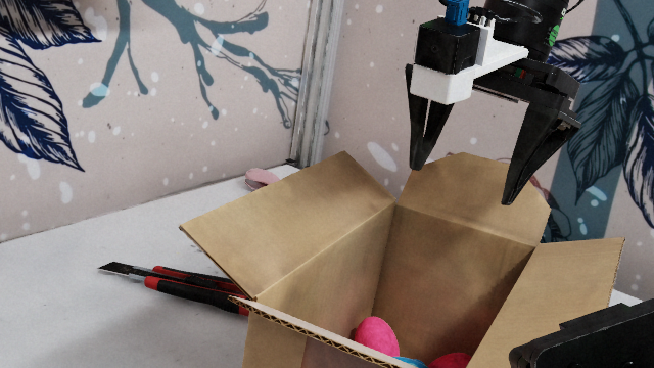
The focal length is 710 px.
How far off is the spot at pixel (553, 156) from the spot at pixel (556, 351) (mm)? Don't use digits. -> seven hundred seventy-one millimetres
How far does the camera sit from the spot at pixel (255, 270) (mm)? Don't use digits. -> four hundred thirty-five millimetres
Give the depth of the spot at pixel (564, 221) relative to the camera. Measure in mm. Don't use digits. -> nine hundred ninety-five millimetres
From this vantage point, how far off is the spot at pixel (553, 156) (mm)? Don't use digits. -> nine hundred eighty-three millimetres
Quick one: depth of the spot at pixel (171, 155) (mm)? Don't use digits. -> one thousand eight millimetres
